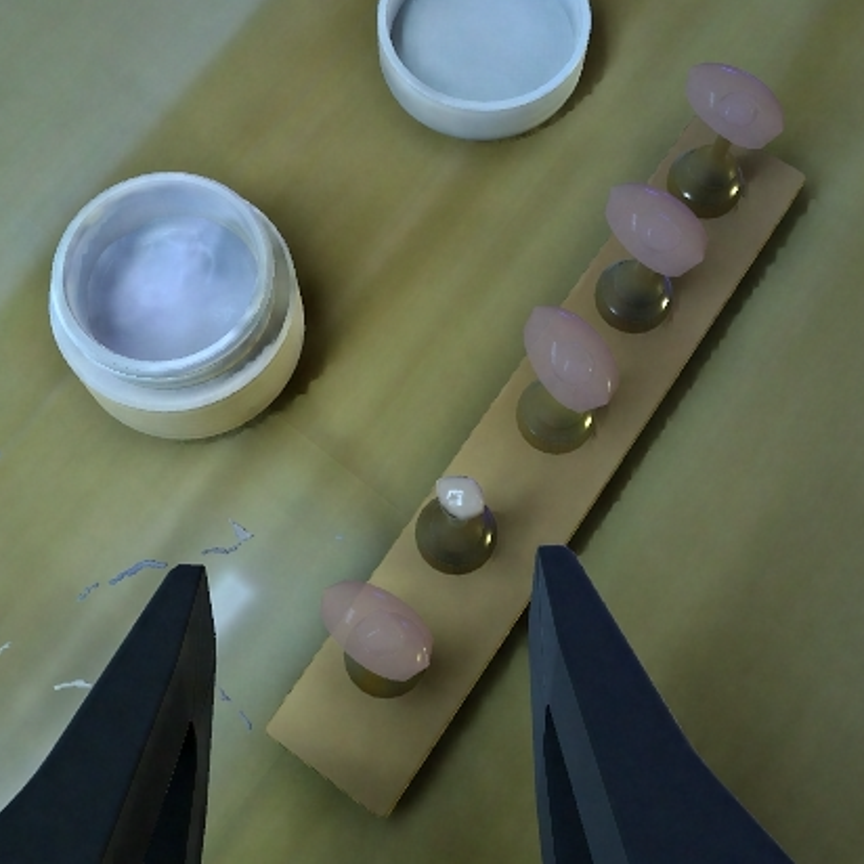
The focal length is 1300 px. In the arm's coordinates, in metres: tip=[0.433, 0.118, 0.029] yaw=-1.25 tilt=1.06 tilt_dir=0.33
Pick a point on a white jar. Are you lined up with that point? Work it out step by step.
White jar: at (185, 282)
Spot straight below the gripper: (375, 615)
Offset right in the picture ≈ -0.029 m
Offset up in the picture ≈ 0.051 m
Picture right, in the arm's axes = (cos(yaw), sin(yaw)) = (cos(-1.25), sin(-1.25)) = (0.315, -0.949)
Picture up, in the arm's axes = (-sin(yaw), cos(yaw)) = (0.949, 0.315)
Move = offset right × picture right + offset up × picture up = -0.029 × (0.315, -0.949) + 0.051 × (0.949, 0.315) = (0.039, 0.044) m
Goal = tip + move = (0.433, 0.118) + (0.039, 0.044) = (0.472, 0.162) m
Length of the move = √(0.039² + 0.044²) = 0.059 m
Lined up (within 0.02 m)? 0.059 ≥ 0.02, so no
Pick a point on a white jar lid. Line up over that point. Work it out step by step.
White jar lid: at (474, 63)
Spot straight below the gripper: (375, 615)
Offset right in the picture ≈ 0.014 m
Offset up in the picture ≈ 0.092 m
Picture right, in the arm's axes = (cos(yaw), sin(yaw)) = (cos(-1.25), sin(-1.25)) = (0.315, -0.949)
Picture up, in the arm's axes = (-sin(yaw), cos(yaw)) = (0.949, 0.315)
Move = offset right × picture right + offset up × picture up = 0.014 × (0.315, -0.949) + 0.092 × (0.949, 0.315) = (0.092, 0.016) m
Goal = tip + move = (0.433, 0.118) + (0.092, 0.016) = (0.525, 0.134) m
Length of the move = √(0.092² + 0.016²) = 0.093 m
Lined up to begin with (within 0.02 m)? 0.093 ≥ 0.02, so no
